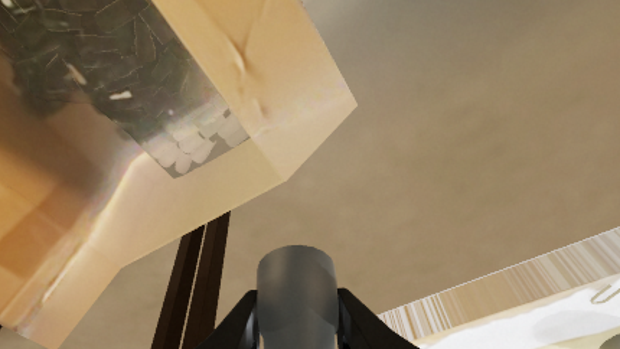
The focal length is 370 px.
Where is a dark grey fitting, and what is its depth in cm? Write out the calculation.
Location: (291, 326)
Opposite edges: (259, 331), (337, 327)
Apparent size = sqrt((337 - 259)^2 + (331 - 327)^2) = 78 px
Physical size ≈ 2.2 cm
Depth = focal length * physical size / apparent size = 370 * 2.2 / 78 = 10.4 cm
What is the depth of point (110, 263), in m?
0.508
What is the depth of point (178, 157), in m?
0.591
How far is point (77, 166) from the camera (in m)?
0.524
